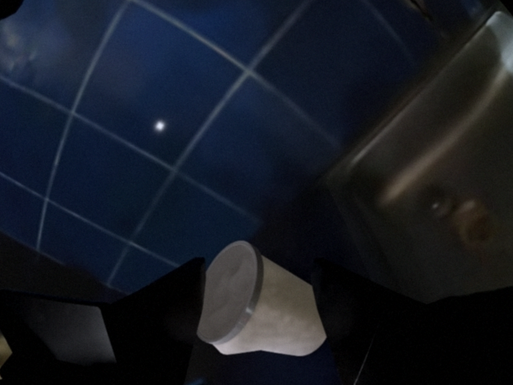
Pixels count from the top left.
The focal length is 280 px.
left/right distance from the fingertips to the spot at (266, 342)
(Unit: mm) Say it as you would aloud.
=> nineteen millimetres to the right
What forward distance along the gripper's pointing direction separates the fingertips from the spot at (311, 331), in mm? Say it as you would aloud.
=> one hundred thirty-one millimetres
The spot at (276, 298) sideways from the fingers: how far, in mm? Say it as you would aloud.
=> twenty-seven millimetres to the right
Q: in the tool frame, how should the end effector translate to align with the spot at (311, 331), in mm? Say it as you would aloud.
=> seventy-three millimetres to the right, one hundred fifty-two millimetres down
